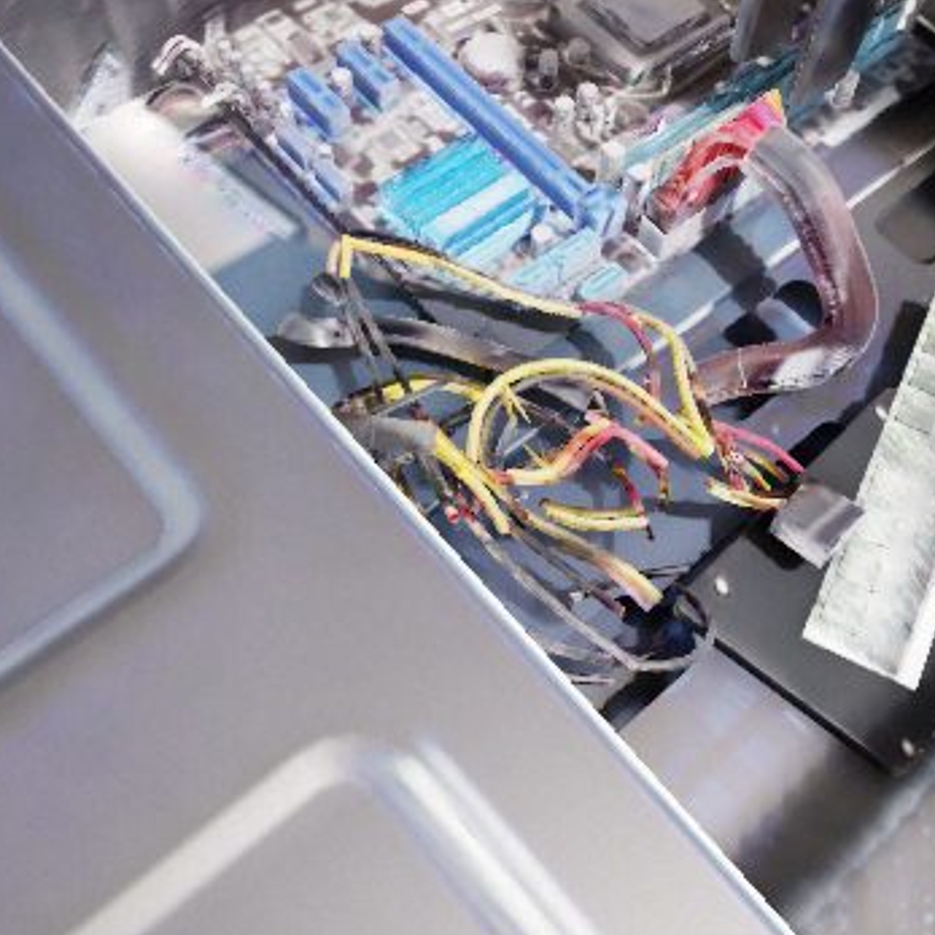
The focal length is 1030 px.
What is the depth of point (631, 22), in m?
0.372
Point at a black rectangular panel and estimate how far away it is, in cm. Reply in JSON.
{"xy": [863, 710], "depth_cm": 26.4}
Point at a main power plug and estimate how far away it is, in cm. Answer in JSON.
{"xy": [699, 184], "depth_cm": 30.9}
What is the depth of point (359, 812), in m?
0.099
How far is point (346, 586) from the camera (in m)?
0.108
